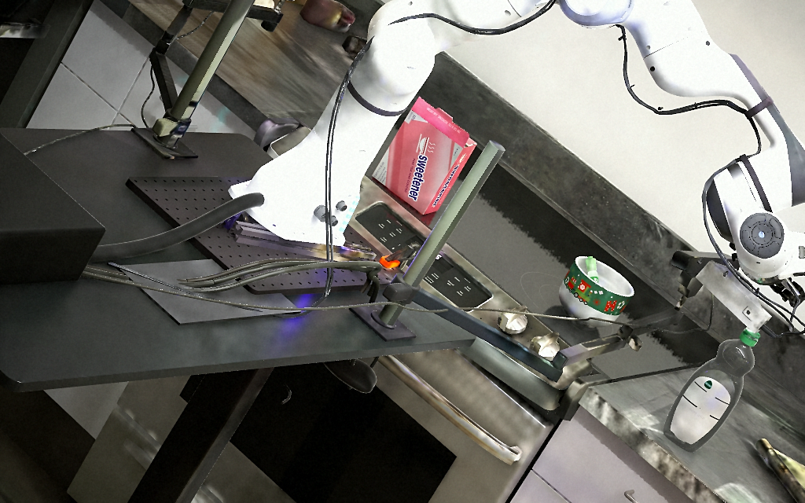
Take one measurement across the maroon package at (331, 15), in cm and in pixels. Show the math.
True size: about 10.7 cm
Opposite edges: (303, 6), (352, 22)
Apparent size = sqrt((352 - 303)^2 + (22 - 6)^2) = 52 px
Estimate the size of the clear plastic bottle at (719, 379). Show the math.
True size: about 21.4 cm
Opposite edges: (676, 445), (744, 343)
Apparent size = sqrt((744 - 676)^2 + (445 - 343)^2) = 123 px
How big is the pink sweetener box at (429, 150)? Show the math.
True size: about 18.1 cm
Opposite edges: (401, 198), (450, 115)
Apparent size = sqrt((450 - 401)^2 + (198 - 115)^2) = 96 px
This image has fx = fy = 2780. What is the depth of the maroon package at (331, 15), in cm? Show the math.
Distance from the camera = focal length * true size / apparent size = 2780 * 10.7 / 52 = 572.0 cm
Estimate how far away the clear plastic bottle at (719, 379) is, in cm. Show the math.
Distance from the camera = focal length * true size / apparent size = 2780 * 21.4 / 123 = 483.7 cm
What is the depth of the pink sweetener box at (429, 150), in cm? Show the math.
Distance from the camera = focal length * true size / apparent size = 2780 * 18.1 / 96 = 524.1 cm
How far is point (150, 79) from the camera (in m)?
5.22
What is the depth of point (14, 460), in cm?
546.9
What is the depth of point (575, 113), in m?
5.47
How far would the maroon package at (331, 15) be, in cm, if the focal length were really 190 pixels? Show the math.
Distance from the camera = focal length * true size / apparent size = 190 * 10.7 / 52 = 39.1 cm
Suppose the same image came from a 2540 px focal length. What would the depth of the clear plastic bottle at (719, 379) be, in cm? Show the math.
Distance from the camera = focal length * true size / apparent size = 2540 * 21.4 / 123 = 441.9 cm
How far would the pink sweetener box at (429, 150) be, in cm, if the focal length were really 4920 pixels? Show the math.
Distance from the camera = focal length * true size / apparent size = 4920 * 18.1 / 96 = 927.6 cm
